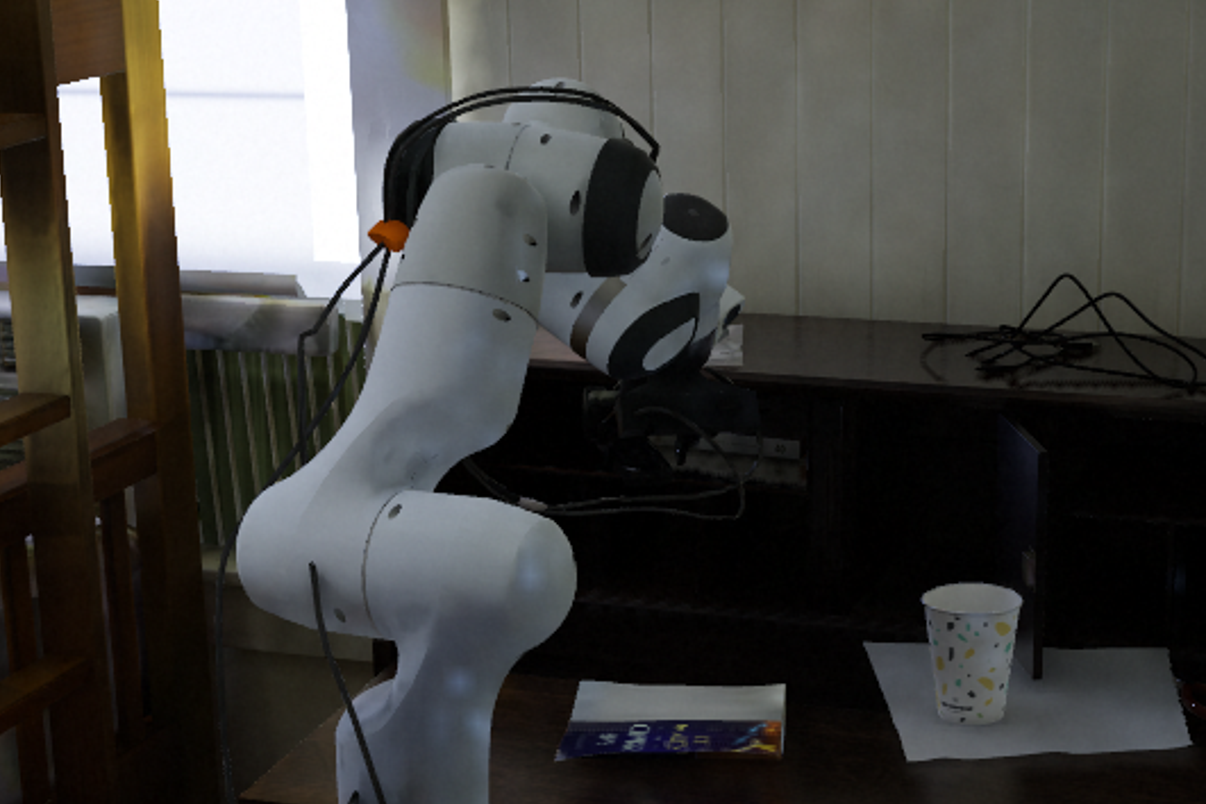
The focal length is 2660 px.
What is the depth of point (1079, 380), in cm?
260.3
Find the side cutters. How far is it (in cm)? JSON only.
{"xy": [1186, 684], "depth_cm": 248.6}
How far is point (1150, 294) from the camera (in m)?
2.79
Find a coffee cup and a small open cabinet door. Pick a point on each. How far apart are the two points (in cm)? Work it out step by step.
Coffee cup: pixel (973, 634), depth ≈ 238.4 cm
Small open cabinet door: pixel (1025, 564), depth ≈ 248.6 cm
Offset across the image ≈ 8.9 cm
Depth offset = 248.6 - 238.4 = 10.2 cm
Distance = √(offset across the image² + depth offset²) = √(8.9² + 10.2²) = 13.5 cm
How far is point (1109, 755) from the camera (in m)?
2.35
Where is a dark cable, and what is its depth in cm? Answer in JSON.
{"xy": [1011, 330], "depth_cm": 269.6}
